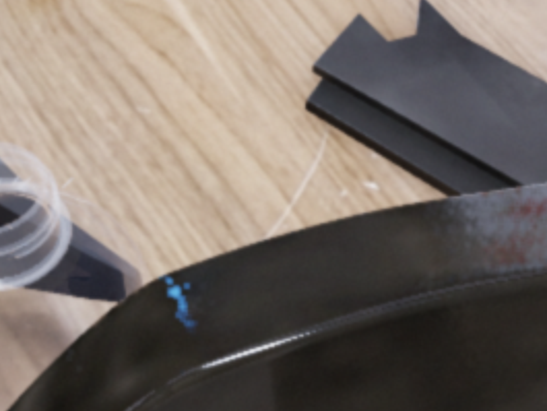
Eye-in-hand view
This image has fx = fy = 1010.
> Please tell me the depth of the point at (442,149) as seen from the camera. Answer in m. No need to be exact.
Approximately 0.42 m
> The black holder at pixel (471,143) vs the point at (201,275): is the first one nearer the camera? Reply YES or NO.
NO
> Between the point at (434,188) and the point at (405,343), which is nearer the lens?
The point at (405,343)
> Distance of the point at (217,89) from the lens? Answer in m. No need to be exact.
Approximately 0.44 m
